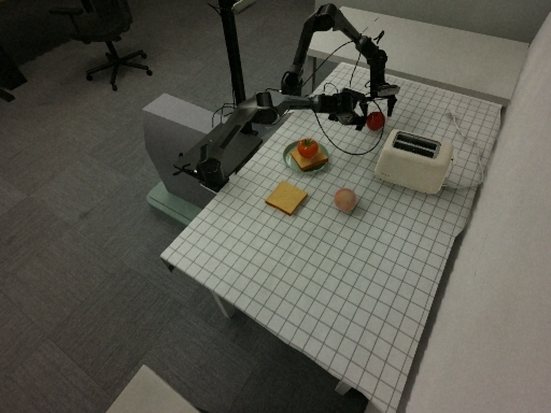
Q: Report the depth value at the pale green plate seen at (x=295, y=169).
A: ~4.1 ft
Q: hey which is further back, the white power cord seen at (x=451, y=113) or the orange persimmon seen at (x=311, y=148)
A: The white power cord
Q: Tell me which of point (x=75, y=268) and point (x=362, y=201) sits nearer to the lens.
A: Point (x=362, y=201)
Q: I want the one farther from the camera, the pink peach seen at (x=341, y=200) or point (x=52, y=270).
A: Point (x=52, y=270)
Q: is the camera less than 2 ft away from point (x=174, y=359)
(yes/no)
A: No
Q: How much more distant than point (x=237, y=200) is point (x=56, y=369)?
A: ~1.2 ft
